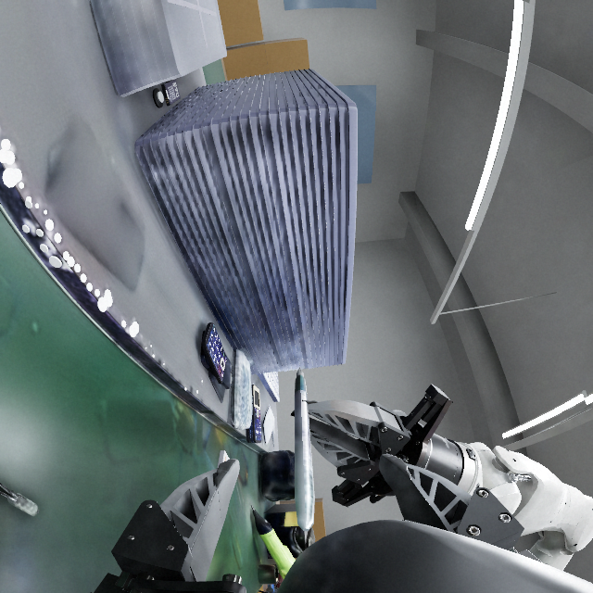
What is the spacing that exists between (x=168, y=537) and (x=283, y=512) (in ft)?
2.378

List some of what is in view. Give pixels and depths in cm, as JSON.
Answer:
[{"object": "dark blue keypad phone", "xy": [216, 357], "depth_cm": 38.3}, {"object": "green electric screwdriver", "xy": [262, 524], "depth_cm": 48.9}, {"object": "bubble wrap bag", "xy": [242, 406], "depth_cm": 45.8}]

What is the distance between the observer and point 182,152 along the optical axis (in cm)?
24.1

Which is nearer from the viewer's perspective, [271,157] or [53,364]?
[53,364]

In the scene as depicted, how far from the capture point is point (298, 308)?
1.469 ft

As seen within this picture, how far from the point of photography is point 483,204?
45.45 inches

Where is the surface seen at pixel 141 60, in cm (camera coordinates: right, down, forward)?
(-13.4, -20.4, 16.6)

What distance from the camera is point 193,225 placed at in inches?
12.21

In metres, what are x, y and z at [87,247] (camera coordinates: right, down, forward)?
(-0.148, -0.035, 0.167)

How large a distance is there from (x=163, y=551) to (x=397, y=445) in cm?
19.6

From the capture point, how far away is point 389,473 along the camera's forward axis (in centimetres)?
13.2

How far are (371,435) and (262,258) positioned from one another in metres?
0.239

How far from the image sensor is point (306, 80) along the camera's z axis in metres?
0.330

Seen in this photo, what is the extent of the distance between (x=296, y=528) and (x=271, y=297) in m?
0.615

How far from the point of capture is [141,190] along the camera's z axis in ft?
0.812

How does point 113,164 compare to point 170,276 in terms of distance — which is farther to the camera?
point 170,276

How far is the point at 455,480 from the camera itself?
0.202 meters

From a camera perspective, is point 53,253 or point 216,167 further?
point 216,167
